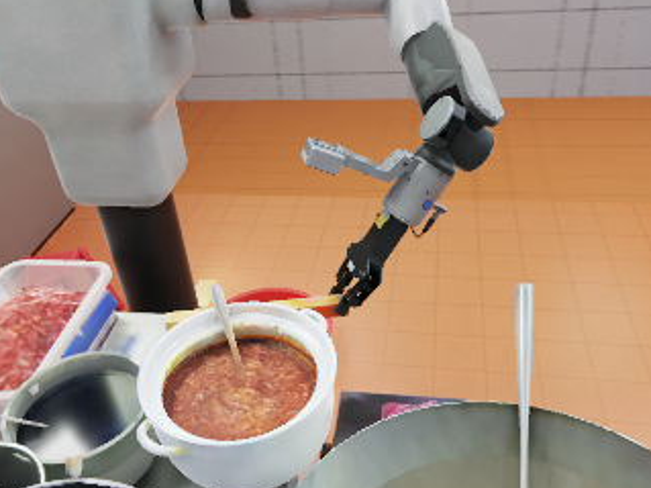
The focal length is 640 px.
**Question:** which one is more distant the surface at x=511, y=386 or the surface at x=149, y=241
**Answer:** surface at x=511, y=386

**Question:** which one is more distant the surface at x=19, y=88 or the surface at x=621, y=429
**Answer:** surface at x=621, y=429

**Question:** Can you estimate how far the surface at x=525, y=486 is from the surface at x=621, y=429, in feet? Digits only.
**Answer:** 3.9

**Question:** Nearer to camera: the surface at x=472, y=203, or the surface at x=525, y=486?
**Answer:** surface at x=525, y=486

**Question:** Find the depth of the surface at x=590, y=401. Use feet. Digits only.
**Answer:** 5.8

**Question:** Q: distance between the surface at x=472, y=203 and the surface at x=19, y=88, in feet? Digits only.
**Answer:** 6.7

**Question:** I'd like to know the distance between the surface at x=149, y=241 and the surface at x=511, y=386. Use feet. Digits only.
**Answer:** 3.9

